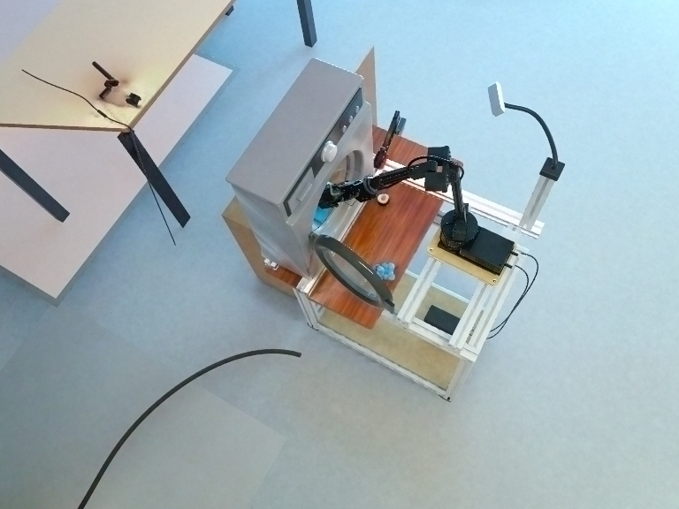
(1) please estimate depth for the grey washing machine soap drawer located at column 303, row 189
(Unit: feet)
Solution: 4.3 feet
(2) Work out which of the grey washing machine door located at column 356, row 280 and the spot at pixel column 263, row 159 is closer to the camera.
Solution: The spot at pixel column 263, row 159
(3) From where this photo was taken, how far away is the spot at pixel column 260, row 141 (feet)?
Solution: 4.3 feet
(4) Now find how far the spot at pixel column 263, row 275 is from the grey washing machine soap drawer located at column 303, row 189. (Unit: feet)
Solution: 3.7 feet
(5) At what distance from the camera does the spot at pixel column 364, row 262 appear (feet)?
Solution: 4.4 feet
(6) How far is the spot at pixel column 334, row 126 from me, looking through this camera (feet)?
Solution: 4.4 feet
